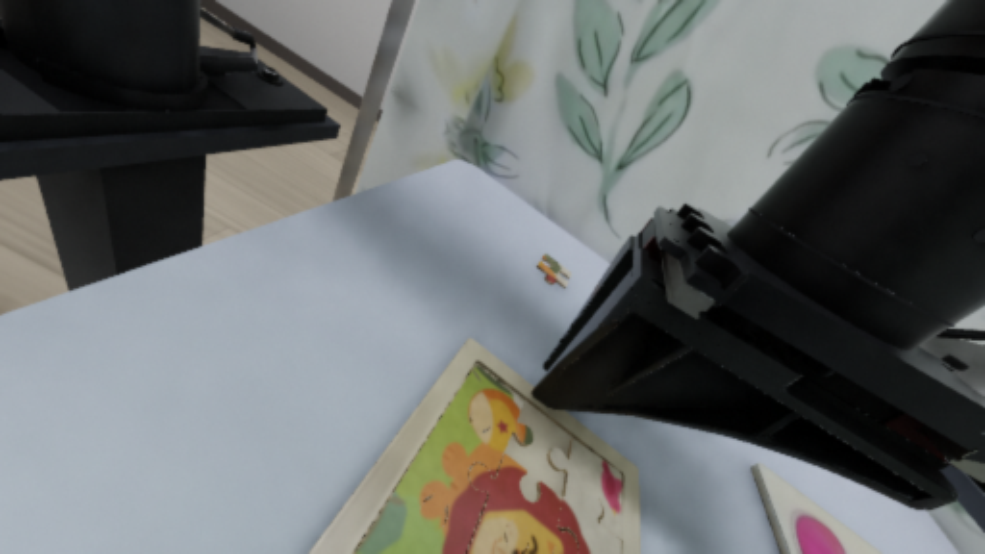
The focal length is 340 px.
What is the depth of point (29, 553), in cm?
7.1
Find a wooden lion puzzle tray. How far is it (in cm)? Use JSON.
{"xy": [349, 520], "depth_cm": 9.8}
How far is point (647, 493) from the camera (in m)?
0.169
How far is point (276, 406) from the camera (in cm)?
11.3
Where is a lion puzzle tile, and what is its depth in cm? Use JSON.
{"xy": [458, 439], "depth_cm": 13.2}
